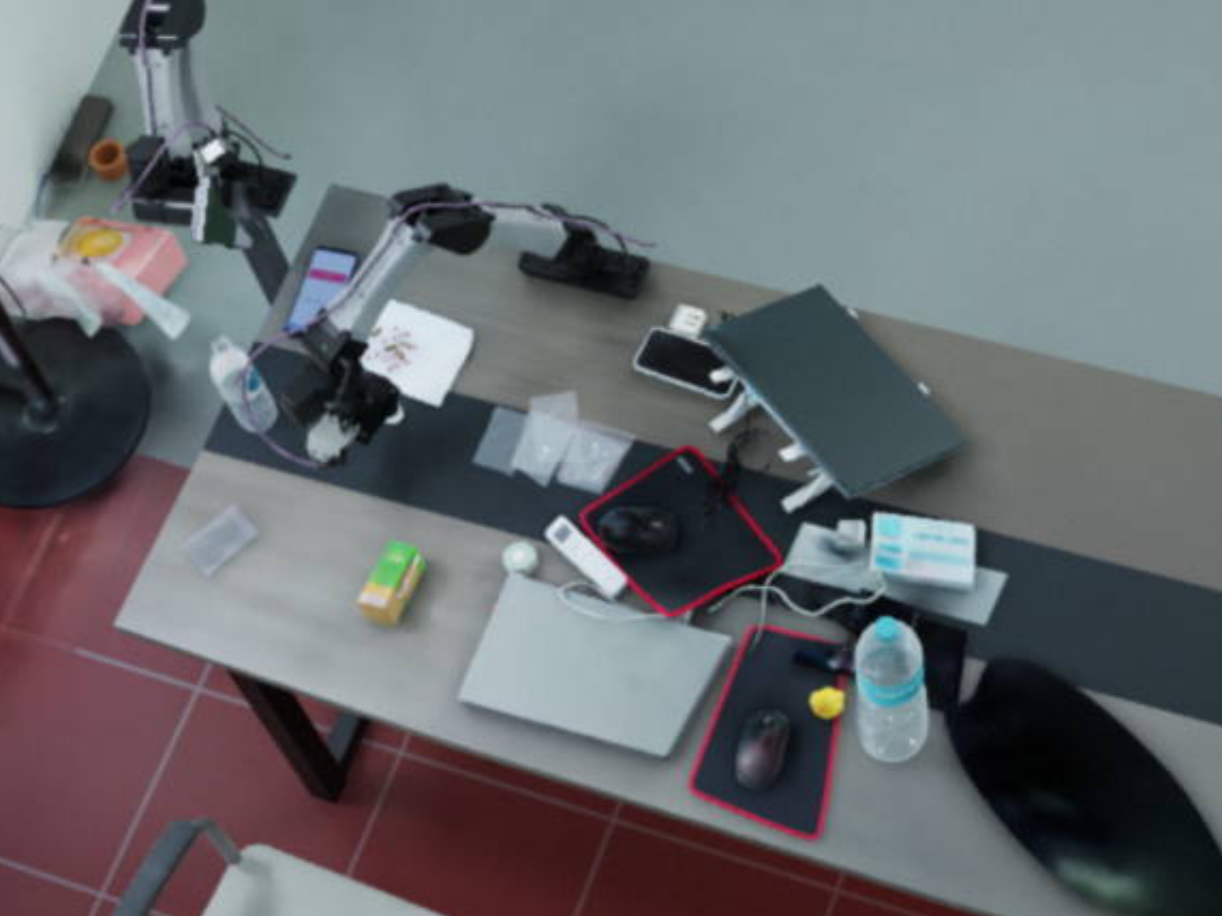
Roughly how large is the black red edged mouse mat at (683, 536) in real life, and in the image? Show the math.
Physical size ≈ 20.1 cm
Opposite edges: (627, 578), (736, 497)
Size in the image = sqrt((736 - 627)^2 + (578 - 497)^2) = 136 px
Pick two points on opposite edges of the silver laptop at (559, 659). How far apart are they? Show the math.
Physical size ≈ 33.5 cm
Opposite edges: (481, 636), (699, 702)
Size in the image = sqrt((699 - 481)^2 + (702 - 636)^2) = 228 px
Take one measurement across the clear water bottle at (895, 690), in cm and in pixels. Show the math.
Physical size ≈ 9.5 cm
Opposite edges: (856, 692), (926, 690)
Size in the image = sqrt((926 - 856)^2 + (692 - 690)^2) = 70 px
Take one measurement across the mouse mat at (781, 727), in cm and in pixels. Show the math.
Physical size ≈ 17.9 cm
Opposite edges: (718, 704), (836, 748)
Size in the image = sqrt((836 - 718)^2 + (748 - 704)^2) = 126 px
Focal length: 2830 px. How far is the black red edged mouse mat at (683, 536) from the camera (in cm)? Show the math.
Distance = focal length * physical size / size in the image = 2830 * 20.1 / 136 = 418.3 cm
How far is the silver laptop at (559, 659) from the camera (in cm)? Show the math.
Distance = focal length * physical size / size in the image = 2830 * 33.5 / 228 = 415.8 cm
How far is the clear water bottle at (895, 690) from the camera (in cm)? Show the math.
Distance = focal length * physical size / size in the image = 2830 * 9.5 / 70 = 384.1 cm
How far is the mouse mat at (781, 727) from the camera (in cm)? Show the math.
Distance = focal length * physical size / size in the image = 2830 * 17.9 / 126 = 402.0 cm
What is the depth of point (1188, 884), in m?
3.722
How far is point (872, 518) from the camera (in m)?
4.080
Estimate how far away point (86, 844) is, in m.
4.853
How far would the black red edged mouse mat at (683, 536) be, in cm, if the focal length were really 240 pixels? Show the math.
Distance = focal length * physical size / size in the image = 240 * 20.1 / 136 = 35.5 cm
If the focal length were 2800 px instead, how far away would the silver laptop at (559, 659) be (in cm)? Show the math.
Distance = focal length * physical size / size in the image = 2800 * 33.5 / 228 = 411.4 cm
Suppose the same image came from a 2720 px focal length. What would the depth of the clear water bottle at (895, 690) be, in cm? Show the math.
Distance = focal length * physical size / size in the image = 2720 * 9.5 / 70 = 369.1 cm
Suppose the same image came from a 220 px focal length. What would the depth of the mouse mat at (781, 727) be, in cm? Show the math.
Distance = focal length * physical size / size in the image = 220 * 17.9 / 126 = 31.3 cm
